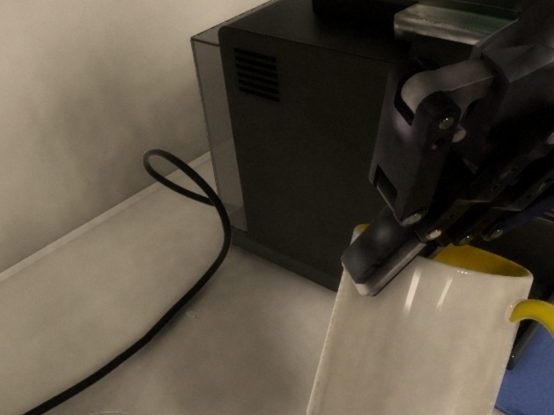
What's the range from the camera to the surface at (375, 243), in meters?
0.264
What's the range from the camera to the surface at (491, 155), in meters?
0.229
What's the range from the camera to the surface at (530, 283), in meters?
0.283
